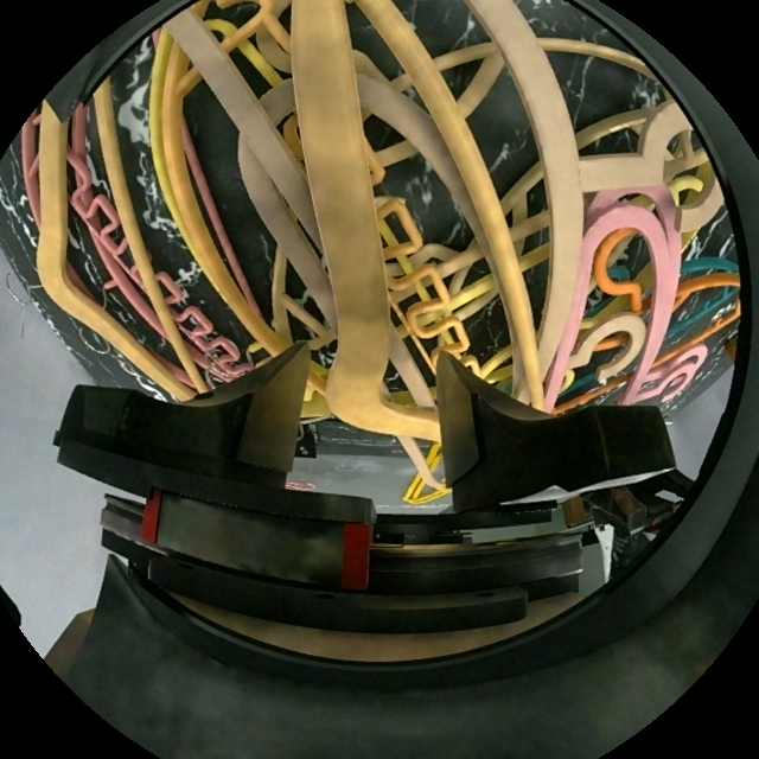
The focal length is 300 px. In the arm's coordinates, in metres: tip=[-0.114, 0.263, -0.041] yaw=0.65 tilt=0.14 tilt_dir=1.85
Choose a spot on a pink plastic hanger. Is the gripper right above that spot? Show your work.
Pink plastic hanger: pixel (608, 223)
Going straight down, the gripper lands at: (376, 330)
Offset right in the image ≈ 0.114 m
Offset up in the image ≈ 0.068 m
Image right, in the arm's axes = (cos(yaw), sin(yaw)) = (cos(0.65), sin(0.65)) = (0.796, 0.605)
Image up, in the arm's axes = (-sin(yaw), cos(yaw)) = (-0.605, 0.796)
Move = offset right × image right + offset up × image up = 0.114 × (0.796, 0.605) + 0.068 × (-0.605, 0.796) = (0.050, 0.123) m
Target = tip + move = (-0.114, 0.263) + (0.050, 0.123) = (-0.064, 0.386) m
Distance to move = √(0.050² + 0.123²) = 0.133 m
Lined up (within 0.02 m)? 0.133 ≥ 0.02, so no
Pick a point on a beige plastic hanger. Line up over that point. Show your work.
Beige plastic hanger: pixel (565, 223)
Going straight down, the gripper lands at: (376, 330)
Offset right in the image ≈ 0.083 m
Offset up in the image ≈ 0.064 m
Image right, in the arm's axes = (cos(yaw), sin(yaw)) = (cos(0.65), sin(0.65)) = (0.796, 0.605)
Image up, in the arm's axes = (-sin(yaw), cos(yaw)) = (-0.605, 0.796)
Move = offset right × image right + offset up × image up = 0.083 × (0.796, 0.605) + 0.064 × (-0.605, 0.796) = (0.027, 0.101) m
Target = tip + move = (-0.114, 0.263) + (0.027, 0.101) = (-0.087, 0.364) m
Distance to move = √(0.027² + 0.101²) = 0.105 m
Already lined up (within 0.02 m)? 0.105 ≥ 0.02, so no
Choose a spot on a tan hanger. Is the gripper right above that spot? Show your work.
Tan hanger: pixel (482, 76)
Going straight down, the gripper lands at: (376, 330)
Offset right in the image ≈ 0.048 m
Offset up in the image ≈ 0.121 m
Image right, in the arm's axes = (cos(yaw), sin(yaw)) = (cos(0.65), sin(0.65)) = (0.796, 0.605)
Image up, in the arm's axes = (-sin(yaw), cos(yaw)) = (-0.605, 0.796)
Move = offset right × image right + offset up × image up = 0.048 × (0.796, 0.605) + 0.121 × (-0.605, 0.796) = (-0.035, 0.125) m
Target = tip + move = (-0.114, 0.263) + (-0.035, 0.125) = (-0.149, 0.388) m
Distance to move = √((-0.035)² + 0.125²) = 0.130 m
Lined up (within 0.02 m)? 0.130 ≥ 0.02, so no
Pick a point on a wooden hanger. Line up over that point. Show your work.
Wooden hanger: pixel (357, 217)
Going straight down, the gripper lands at: (376, 330)
Offset right in the image ≈ -0.007 m
Offset up in the image ≈ 0.060 m
Image right, in the arm's axes = (cos(yaw), sin(yaw)) = (cos(0.65), sin(0.65)) = (0.796, 0.605)
Image up, in the arm's axes = (-sin(yaw), cos(yaw)) = (-0.605, 0.796)
Move = offset right × image right + offset up × image up = -0.007 × (0.796, 0.605) + 0.060 × (-0.605, 0.796) = (-0.042, 0.044) m
Target = tip + move = (-0.114, 0.263) + (-0.042, 0.044) = (-0.156, 0.307) m
Distance to move = √((-0.042)² + 0.044²) = 0.061 m
Already lined up (within 0.02 m)? 0.061 ≥ 0.02, so no
